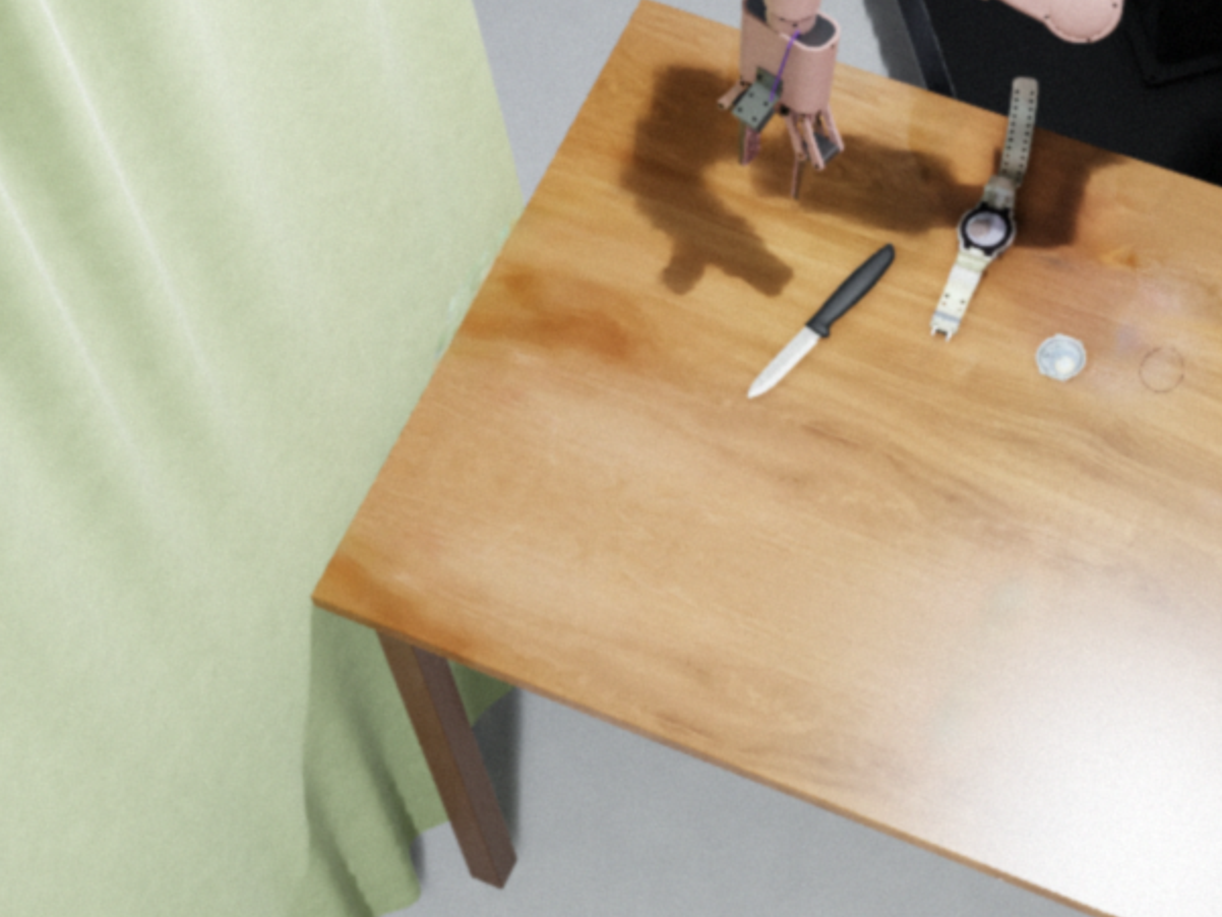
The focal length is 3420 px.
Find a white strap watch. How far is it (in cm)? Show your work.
Pixel: (991, 232)
Opposite edges: (945, 335), (1036, 100)
Apparent size = √((1036 - 945)² + (335 - 100)²) = 252 px
Real size ≈ 24.5 cm
Distance from the camera = focal length × real size / apparent size = 3420 × 24.5 / 252 = 332.5 cm
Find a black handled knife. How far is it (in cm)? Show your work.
Pixel: (806, 340)
Opposite edges: (760, 394), (892, 245)
Apparent size = √((892 - 760)² + (394 - 245)²) = 199 px
Real size ≈ 18.9 cm
Distance from the camera = focal length × real size / apparent size = 3420 × 18.9 / 199 = 324.8 cm
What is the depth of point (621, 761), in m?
3.797
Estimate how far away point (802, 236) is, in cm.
318.1
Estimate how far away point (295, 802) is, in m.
3.267
